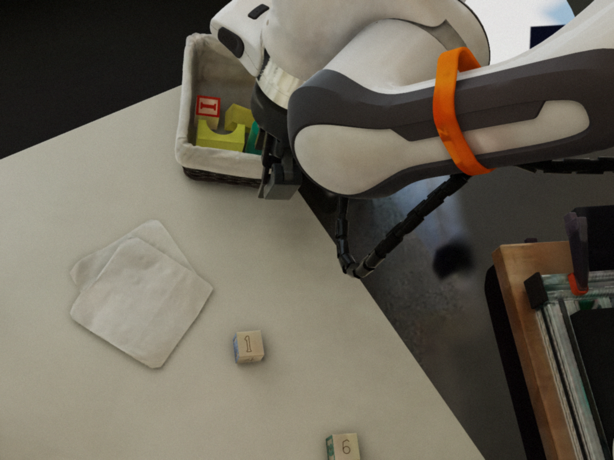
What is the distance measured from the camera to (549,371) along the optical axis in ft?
3.086

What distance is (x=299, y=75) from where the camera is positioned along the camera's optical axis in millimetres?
604

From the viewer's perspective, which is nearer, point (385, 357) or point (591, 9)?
point (591, 9)

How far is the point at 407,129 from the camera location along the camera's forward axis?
462mm

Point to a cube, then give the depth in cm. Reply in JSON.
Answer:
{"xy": [250, 349], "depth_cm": 85.0}

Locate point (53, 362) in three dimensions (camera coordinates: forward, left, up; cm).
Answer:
(82.5, 28.2, -14.9)

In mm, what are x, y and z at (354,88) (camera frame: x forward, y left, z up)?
(487, -31, 93)

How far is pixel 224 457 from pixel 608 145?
1.880ft

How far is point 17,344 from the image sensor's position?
825 millimetres

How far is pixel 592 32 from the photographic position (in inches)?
15.44

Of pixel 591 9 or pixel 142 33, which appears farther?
pixel 142 33

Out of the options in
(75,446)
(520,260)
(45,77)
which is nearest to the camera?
(75,446)

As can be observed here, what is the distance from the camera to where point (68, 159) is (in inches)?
36.59

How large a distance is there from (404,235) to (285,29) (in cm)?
19.0

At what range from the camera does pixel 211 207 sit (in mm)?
946

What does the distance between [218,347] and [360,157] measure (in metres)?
0.446

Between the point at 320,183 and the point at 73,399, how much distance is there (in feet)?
1.459

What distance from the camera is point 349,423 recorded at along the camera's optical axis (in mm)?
870

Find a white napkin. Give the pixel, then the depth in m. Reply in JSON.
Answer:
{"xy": [156, 312], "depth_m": 0.868}
